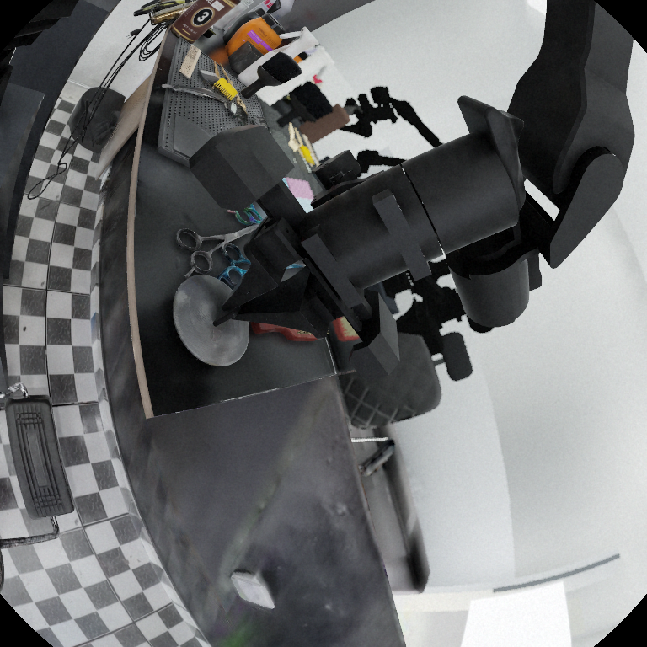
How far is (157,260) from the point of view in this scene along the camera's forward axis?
212 mm

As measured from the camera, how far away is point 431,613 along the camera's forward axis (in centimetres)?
29.1

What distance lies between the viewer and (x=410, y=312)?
0.361m

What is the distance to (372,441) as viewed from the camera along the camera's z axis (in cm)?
37.6

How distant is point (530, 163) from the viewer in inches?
4.33

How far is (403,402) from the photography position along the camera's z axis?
1.178ft

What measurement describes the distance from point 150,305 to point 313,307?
126 millimetres

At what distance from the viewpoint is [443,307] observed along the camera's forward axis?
341mm

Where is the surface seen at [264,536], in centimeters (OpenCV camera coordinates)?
(-12.0, 42.9, 46.9)

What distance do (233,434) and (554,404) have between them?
52.5cm

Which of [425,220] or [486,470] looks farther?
[486,470]

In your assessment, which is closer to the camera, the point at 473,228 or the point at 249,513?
the point at 473,228

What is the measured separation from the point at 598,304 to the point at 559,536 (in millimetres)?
314

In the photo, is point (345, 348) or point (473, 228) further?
point (345, 348)

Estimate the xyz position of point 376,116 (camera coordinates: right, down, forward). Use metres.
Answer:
(0.089, -0.344, 0.393)

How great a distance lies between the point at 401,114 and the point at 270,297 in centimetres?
39.7

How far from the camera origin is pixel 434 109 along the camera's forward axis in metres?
0.345
